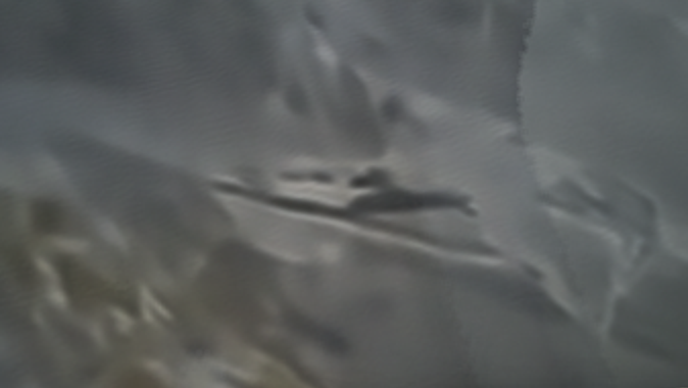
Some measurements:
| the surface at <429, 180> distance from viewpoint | 29.1 cm |
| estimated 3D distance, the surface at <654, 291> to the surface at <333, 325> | 7.1 cm |
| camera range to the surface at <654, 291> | 27.7 cm |
